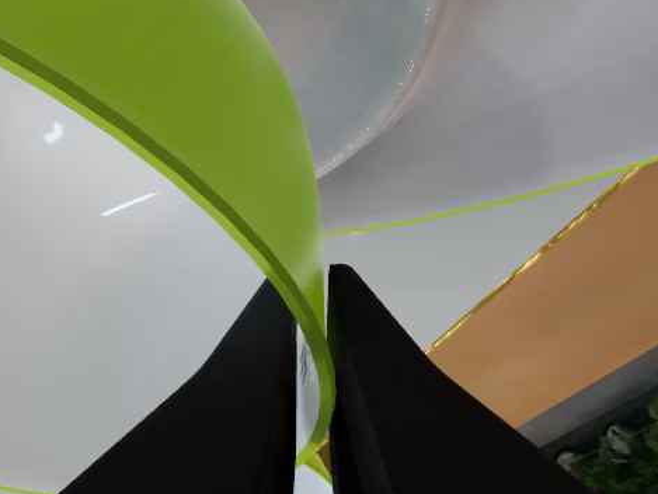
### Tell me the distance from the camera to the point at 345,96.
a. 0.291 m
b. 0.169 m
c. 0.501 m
b. 0.169 m

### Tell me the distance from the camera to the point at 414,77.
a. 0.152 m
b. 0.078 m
a. 0.152 m

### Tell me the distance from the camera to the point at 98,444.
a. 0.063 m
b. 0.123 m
b. 0.123 m

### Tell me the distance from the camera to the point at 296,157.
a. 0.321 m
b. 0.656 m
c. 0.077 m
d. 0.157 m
c. 0.077 m

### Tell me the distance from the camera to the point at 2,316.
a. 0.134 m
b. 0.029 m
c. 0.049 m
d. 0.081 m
a. 0.134 m

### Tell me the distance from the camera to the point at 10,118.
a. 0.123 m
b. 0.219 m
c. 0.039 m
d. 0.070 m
a. 0.123 m

